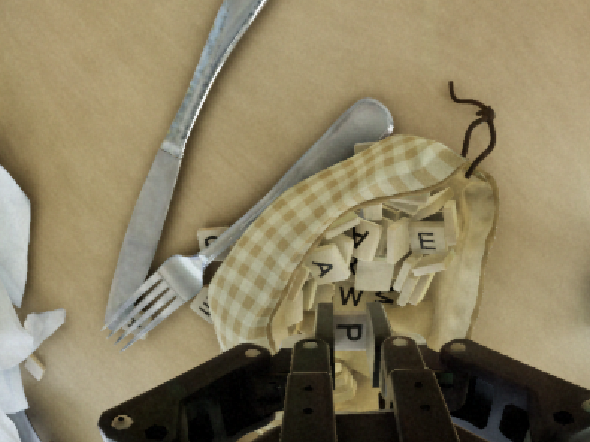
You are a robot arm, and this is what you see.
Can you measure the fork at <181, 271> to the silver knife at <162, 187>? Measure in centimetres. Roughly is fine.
5
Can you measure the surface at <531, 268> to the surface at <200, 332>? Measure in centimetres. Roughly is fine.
21
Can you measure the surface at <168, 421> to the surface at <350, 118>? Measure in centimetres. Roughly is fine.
16
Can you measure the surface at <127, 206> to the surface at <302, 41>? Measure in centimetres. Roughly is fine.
14
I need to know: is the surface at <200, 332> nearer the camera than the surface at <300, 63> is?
no
